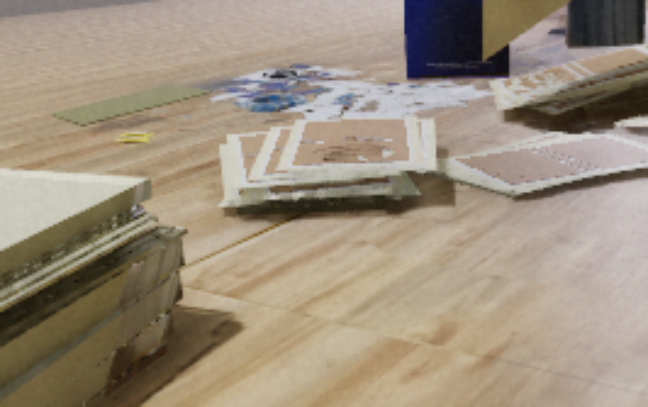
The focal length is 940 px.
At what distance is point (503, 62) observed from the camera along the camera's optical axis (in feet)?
5.694

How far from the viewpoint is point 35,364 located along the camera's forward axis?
1.920 ft

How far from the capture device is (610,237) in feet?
2.888

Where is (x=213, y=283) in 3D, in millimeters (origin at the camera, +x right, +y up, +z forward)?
(-96, -71, 827)

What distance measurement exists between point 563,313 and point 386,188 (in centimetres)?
32.2

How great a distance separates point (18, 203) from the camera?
26.40 inches

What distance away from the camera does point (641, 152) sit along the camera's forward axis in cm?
113.1

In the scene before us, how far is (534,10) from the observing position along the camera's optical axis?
131.1cm

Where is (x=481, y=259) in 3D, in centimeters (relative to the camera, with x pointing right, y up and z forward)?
(14.4, -5.1, 84.5)

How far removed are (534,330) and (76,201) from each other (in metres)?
0.345

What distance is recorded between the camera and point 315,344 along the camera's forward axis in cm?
69.5

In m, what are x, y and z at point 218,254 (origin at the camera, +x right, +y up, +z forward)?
(-0.100, -0.049, 0.899)

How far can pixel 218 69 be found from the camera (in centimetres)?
201.1

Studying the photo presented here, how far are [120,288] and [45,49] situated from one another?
1.929 metres

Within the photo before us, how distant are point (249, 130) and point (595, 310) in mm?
795

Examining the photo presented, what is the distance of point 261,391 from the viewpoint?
0.632 metres

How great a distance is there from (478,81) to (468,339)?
3.625 feet
